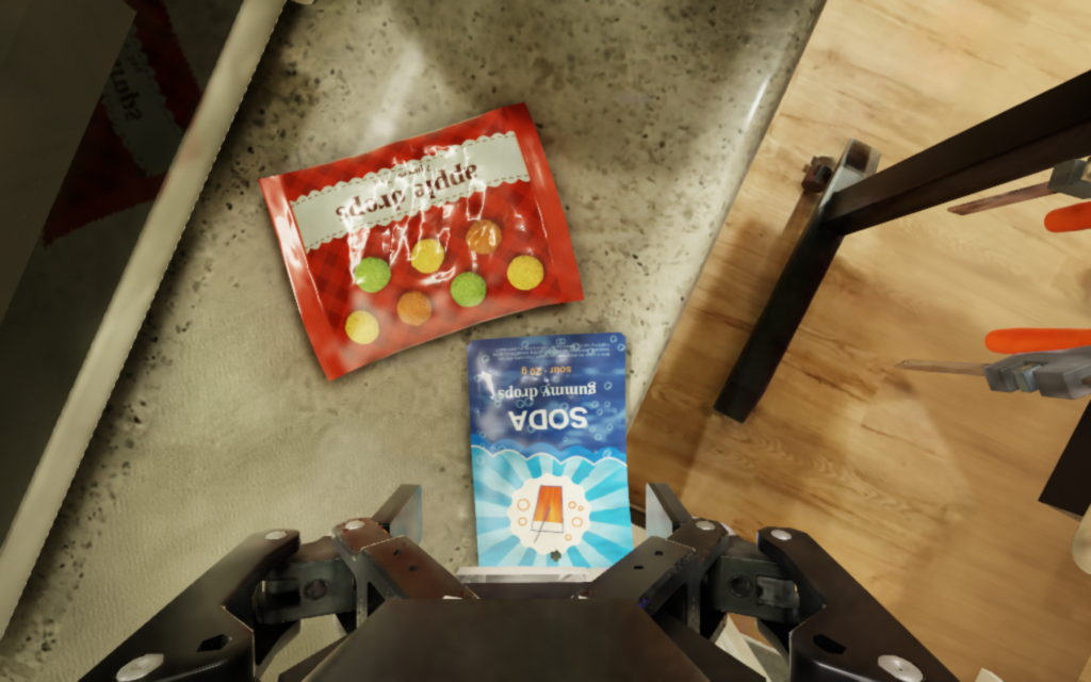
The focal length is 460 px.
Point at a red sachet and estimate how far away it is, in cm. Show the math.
Location: (452, 241)
Edges: (290, 281), (558, 196)
Span in the image = √((558 − 290)² + (281 − 196)²) = 281 px
True span ≈ 13.6 cm
Depth = focal length × true span / span in the image = 460 × 13.6 / 281 = 22.3 cm
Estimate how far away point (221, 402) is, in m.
0.24
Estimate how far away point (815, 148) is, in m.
1.09
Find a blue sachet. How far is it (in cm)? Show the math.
Location: (525, 452)
Edges: (471, 455), (626, 449)
Span in the image = √((626 − 471)² + (455 − 449)²) = 155 px
True span ≈ 7.9 cm
Depth = focal length × true span / span in the image = 460 × 7.9 / 155 = 23.4 cm
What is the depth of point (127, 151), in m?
0.16
